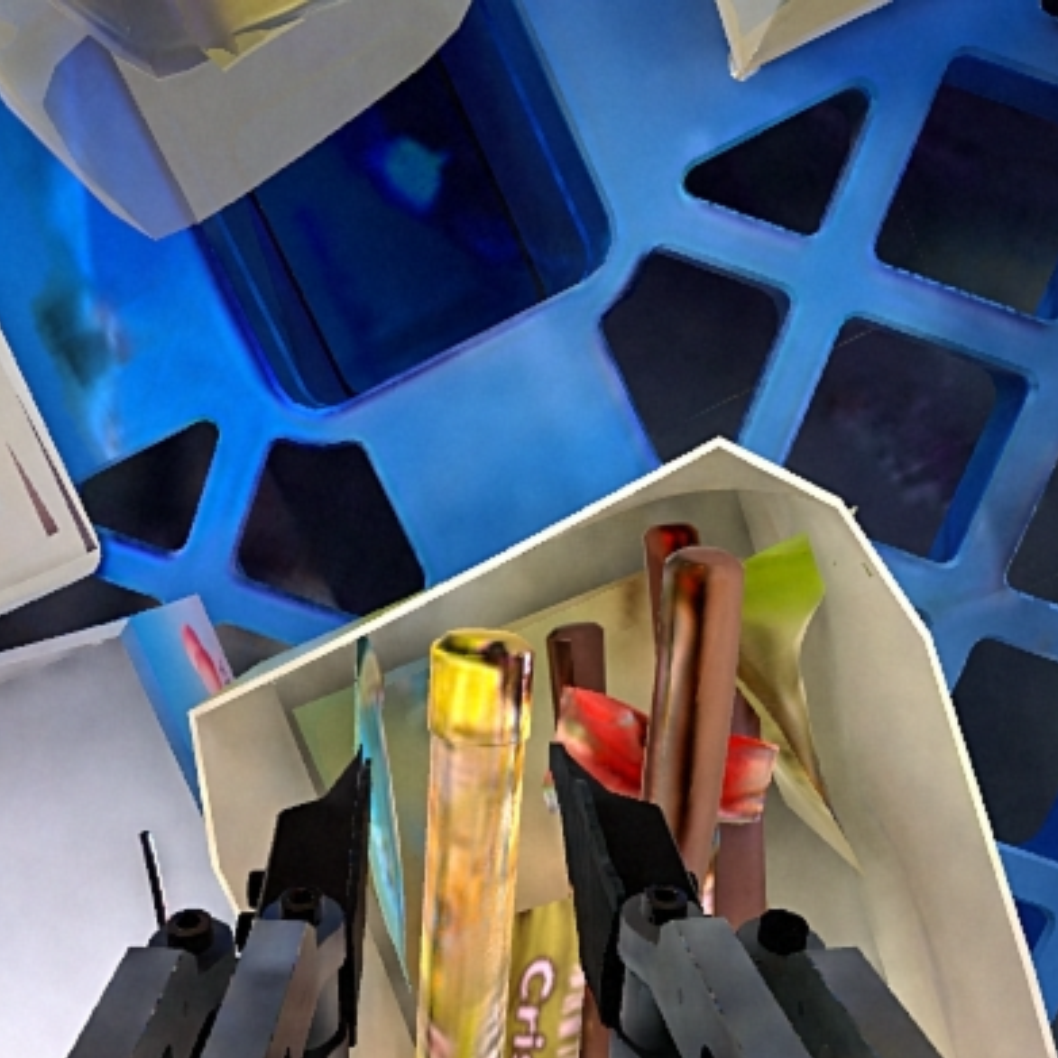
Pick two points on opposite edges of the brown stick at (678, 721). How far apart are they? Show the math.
Real size ~ 1.8 cm
Endpoints: (649, 718), (730, 727)
Size in the image = sqrt((730 - 649)**2 + (727 - 718)**2) = 81 px
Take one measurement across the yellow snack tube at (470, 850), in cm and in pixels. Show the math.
Real size ~ 2.2 cm
Endpoints: (427, 848), (516, 853)
Size in the image = sqrt((516 - 427)**2 + (853 - 848)**2) = 89 px
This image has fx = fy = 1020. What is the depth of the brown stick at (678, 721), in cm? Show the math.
Depth = focal length * real size / size in the image = 1020 * 1.8 / 81 = 22.7 cm
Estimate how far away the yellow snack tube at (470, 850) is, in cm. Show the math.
Depth = focal length * real size / size in the image = 1020 * 2.2 / 89 = 25.2 cm
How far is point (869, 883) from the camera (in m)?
0.286
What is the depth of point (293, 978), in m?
0.103
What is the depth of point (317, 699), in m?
0.298
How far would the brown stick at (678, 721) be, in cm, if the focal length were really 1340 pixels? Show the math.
Depth = focal length * real size / size in the image = 1340 * 1.8 / 81 = 29.8 cm
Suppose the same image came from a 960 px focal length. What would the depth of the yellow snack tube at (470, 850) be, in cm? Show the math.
Depth = focal length * real size / size in the image = 960 * 2.2 / 89 = 23.7 cm
